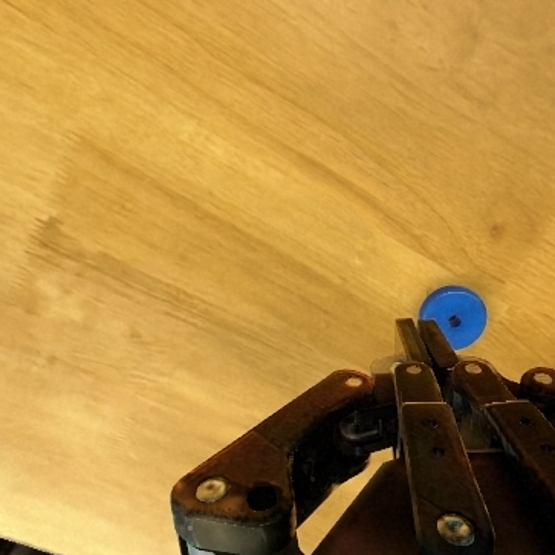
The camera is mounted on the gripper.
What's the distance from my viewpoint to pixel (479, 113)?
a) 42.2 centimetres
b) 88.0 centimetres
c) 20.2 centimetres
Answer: c
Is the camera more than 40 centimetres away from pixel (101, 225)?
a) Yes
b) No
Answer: b
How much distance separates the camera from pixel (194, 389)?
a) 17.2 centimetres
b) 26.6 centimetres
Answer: b
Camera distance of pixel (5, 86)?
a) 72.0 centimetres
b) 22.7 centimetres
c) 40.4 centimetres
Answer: b
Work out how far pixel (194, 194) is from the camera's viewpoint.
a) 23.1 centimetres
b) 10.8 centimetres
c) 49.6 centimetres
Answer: a
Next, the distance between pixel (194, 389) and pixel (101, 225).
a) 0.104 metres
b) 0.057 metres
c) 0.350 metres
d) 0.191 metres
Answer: a
